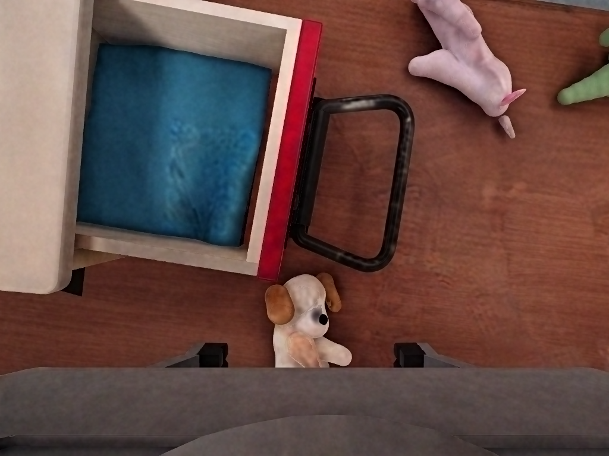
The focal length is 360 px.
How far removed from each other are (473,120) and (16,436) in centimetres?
26.8

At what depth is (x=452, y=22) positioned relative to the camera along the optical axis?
0.21 meters

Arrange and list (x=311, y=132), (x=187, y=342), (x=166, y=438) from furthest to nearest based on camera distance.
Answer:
1. (x=187, y=342)
2. (x=311, y=132)
3. (x=166, y=438)

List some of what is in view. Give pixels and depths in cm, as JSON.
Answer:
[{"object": "pink plush toy", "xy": [487, 78], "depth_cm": 22.0}, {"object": "green plush toy", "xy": [586, 88], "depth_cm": 22.6}, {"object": "open drawer", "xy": [292, 46], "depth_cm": 15.3}]

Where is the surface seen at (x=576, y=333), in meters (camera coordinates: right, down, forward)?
(0.188, 0.074, 0.249)

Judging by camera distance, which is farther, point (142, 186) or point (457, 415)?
point (142, 186)

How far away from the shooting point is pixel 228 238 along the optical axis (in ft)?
0.64

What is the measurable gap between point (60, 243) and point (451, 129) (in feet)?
0.75

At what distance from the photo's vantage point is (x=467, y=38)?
0.715 feet

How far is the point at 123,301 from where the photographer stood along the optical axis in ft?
0.78

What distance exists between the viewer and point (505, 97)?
0.694 feet

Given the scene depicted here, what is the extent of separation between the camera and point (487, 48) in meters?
0.22

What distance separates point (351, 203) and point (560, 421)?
16.9 cm

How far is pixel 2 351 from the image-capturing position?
23.5 cm

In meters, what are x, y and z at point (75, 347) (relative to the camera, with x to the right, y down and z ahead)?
(-0.150, 0.079, 0.236)

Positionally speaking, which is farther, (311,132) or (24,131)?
(311,132)

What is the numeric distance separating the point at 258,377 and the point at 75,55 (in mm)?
133

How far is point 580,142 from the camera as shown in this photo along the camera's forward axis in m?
0.24
